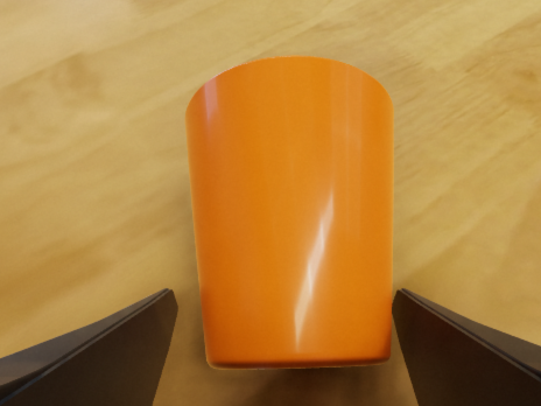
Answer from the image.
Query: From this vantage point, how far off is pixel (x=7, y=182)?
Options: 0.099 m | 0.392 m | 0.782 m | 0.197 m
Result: 0.197 m
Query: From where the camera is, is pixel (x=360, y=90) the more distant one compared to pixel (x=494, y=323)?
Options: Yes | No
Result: No
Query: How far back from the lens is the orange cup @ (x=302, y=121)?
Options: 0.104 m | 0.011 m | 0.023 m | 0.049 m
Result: 0.104 m
